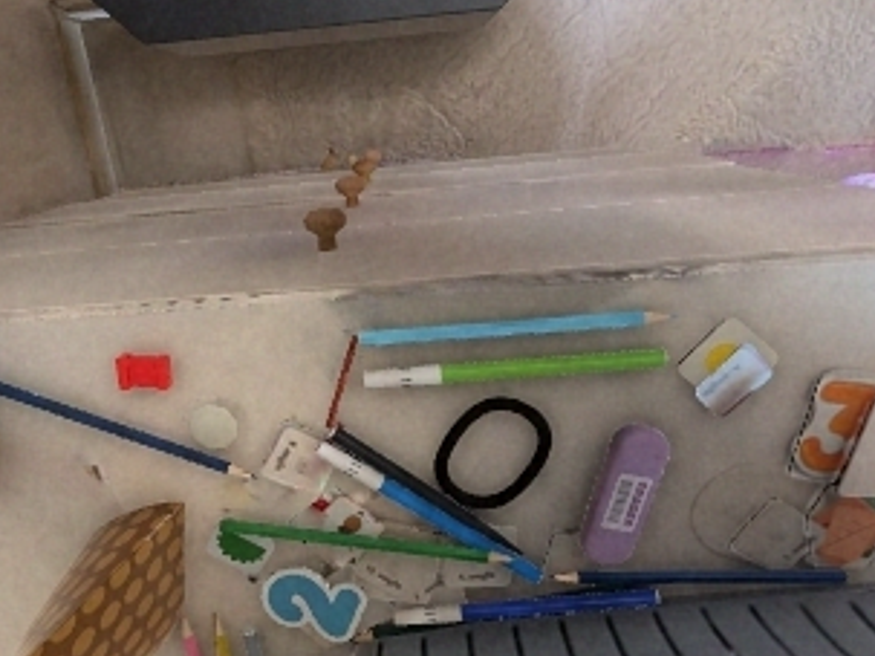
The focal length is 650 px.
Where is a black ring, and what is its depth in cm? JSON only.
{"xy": [527, 475], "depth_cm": 35.8}
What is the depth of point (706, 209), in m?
0.463
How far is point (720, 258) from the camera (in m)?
0.342
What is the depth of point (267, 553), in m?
0.387
